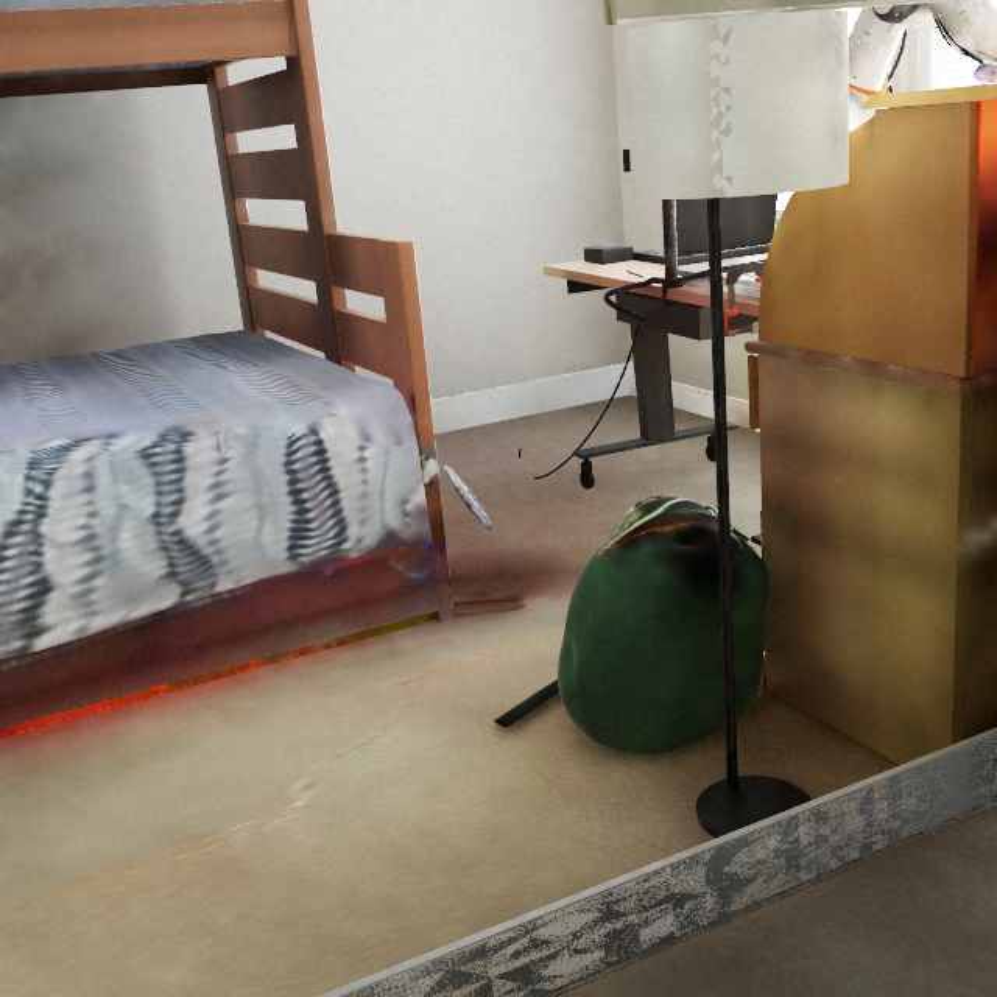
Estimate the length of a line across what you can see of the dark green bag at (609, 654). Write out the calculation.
Physical size ~ 39.6 cm
Opposite edges: (609, 537), (609, 747)
Apparent size = 747 - 537 = 210 px
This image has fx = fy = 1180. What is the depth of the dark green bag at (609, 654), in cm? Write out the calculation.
Depth = focal length * physical size / apparent size = 1180 * 39.6 / 210 = 222.5 cm
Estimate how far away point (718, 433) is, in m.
1.872
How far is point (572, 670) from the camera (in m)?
2.260
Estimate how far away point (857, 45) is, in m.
2.680
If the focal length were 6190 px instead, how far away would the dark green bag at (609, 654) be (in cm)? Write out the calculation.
Depth = focal length * physical size / apparent size = 6190 * 39.6 / 210 = 1167.3 cm
